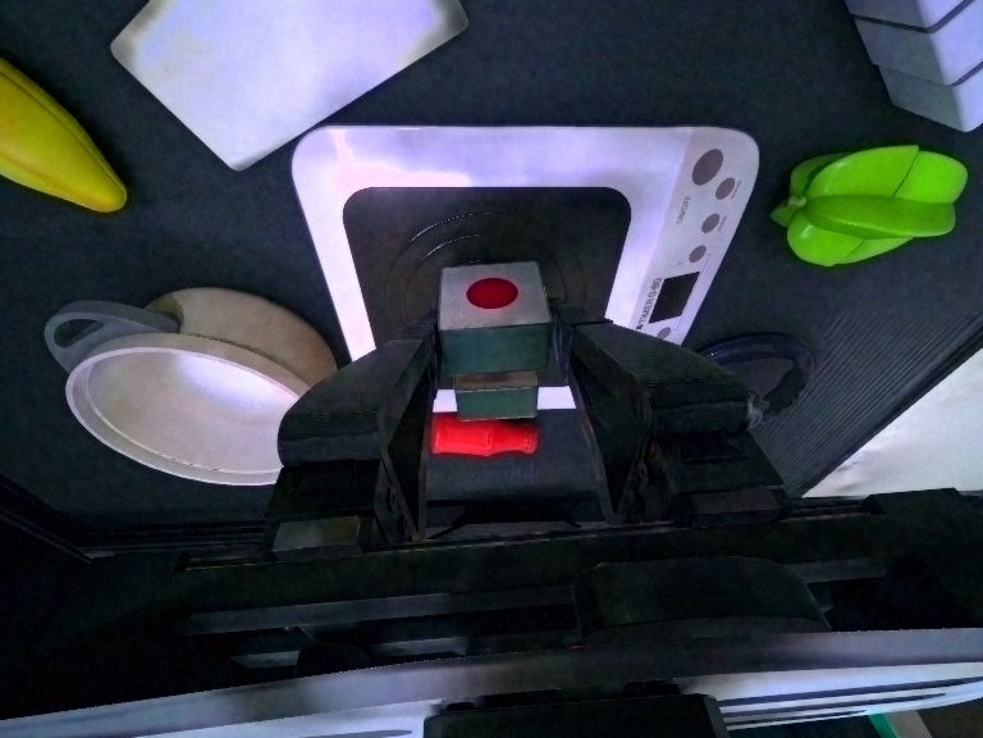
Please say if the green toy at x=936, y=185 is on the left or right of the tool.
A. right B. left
A. right
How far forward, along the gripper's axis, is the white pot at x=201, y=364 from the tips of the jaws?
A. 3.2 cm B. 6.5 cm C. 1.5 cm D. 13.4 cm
B. 6.5 cm
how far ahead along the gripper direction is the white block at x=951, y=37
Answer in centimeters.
2.6 cm.
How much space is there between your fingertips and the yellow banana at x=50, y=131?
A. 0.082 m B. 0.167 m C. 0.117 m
B. 0.167 m
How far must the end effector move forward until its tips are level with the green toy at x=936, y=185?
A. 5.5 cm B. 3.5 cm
B. 3.5 cm
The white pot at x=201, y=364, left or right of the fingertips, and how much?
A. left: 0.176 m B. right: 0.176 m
A. left: 0.176 m
